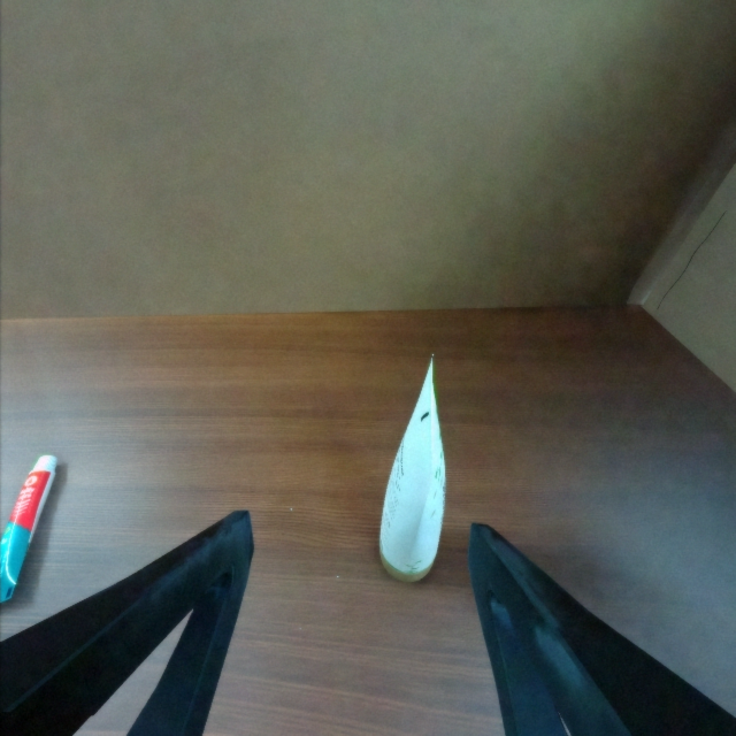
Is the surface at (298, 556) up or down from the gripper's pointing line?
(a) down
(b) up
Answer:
a
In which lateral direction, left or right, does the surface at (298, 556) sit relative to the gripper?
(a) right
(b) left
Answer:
b
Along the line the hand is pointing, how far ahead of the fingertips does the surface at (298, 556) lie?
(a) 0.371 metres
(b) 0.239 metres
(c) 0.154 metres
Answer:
c
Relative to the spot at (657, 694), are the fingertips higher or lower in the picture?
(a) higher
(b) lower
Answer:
a
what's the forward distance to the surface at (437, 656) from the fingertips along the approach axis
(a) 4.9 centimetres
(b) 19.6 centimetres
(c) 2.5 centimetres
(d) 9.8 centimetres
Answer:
d
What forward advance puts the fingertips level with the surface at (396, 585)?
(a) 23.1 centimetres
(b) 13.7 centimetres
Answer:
b
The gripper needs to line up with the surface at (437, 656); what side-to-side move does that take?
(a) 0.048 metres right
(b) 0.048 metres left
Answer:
a
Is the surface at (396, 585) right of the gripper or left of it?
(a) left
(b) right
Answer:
b
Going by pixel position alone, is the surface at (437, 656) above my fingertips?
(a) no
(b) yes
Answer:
a
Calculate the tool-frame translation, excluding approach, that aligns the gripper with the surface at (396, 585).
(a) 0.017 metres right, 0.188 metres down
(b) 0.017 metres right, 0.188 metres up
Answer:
a
